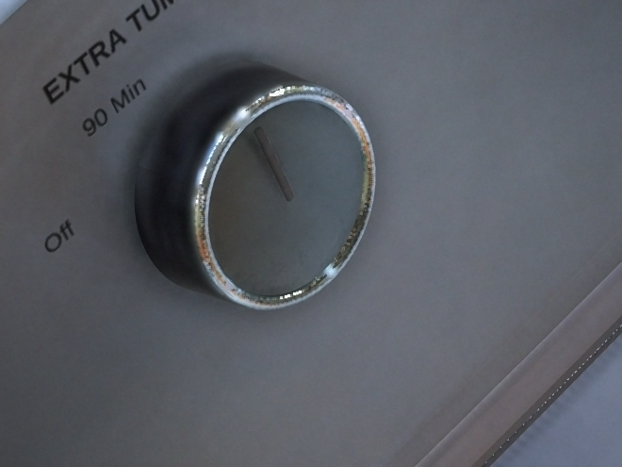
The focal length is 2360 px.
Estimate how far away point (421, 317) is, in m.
0.560
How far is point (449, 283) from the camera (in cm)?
56.4
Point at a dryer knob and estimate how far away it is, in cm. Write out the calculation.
Pixel: (279, 149)
Opposite edges: (213, 298), (296, 75)
Size in the image = √((296 − 213)² + (298 − 75)²) = 238 px
Actual size ≈ 4.9 cm
Distance = focal length × actual size ÷ size in the image = 2360 × 4.9 ÷ 238 = 48.6 cm
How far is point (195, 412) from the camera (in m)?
0.520
